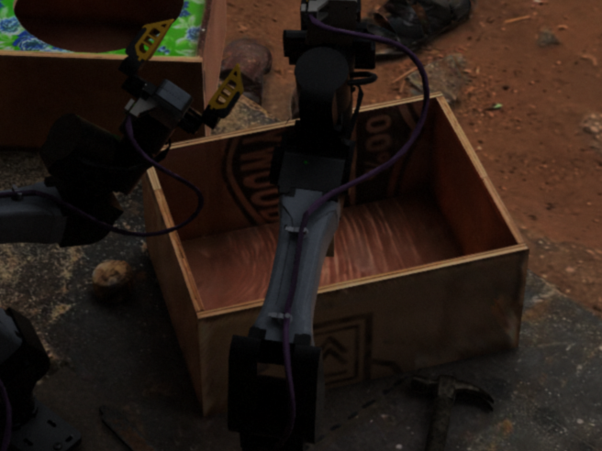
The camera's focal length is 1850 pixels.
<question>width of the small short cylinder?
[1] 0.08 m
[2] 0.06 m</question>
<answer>2</answer>
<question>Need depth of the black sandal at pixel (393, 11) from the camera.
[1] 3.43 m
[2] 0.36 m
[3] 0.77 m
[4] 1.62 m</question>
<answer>1</answer>
